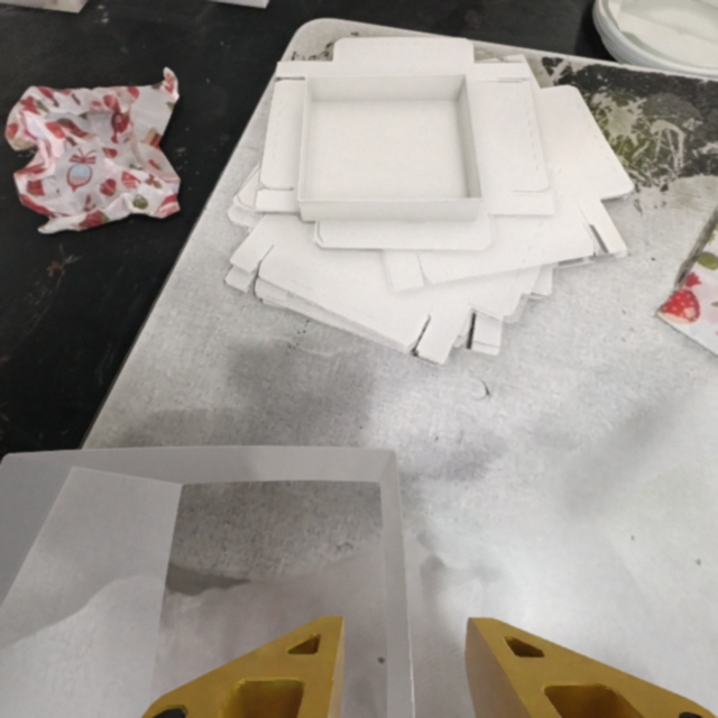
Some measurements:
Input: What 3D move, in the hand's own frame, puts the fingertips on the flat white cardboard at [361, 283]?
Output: left by 0.8 cm, up by 6.3 cm, forward by 15.9 cm
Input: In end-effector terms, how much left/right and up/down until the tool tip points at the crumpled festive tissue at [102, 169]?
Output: left by 18.9 cm, up by 13.7 cm
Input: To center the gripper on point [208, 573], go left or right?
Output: left
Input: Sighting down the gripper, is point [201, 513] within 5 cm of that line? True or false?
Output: false
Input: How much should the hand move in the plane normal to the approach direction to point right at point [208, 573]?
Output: left by 7.6 cm, down by 5.8 cm
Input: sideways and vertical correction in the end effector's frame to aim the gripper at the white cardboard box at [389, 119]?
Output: right by 1.1 cm, up by 16.5 cm
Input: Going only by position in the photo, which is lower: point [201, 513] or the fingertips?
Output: the fingertips
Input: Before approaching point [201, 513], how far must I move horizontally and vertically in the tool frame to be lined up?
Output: left by 8.3 cm, down by 3.8 cm
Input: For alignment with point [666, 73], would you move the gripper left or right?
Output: right
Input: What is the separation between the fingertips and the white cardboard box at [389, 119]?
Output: 27.9 cm
